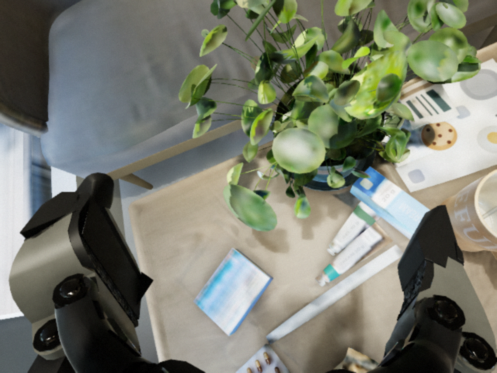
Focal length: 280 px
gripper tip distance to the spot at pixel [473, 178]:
0.435 m.
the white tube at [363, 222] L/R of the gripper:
Right.
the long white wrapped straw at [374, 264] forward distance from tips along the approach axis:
0.145 m.
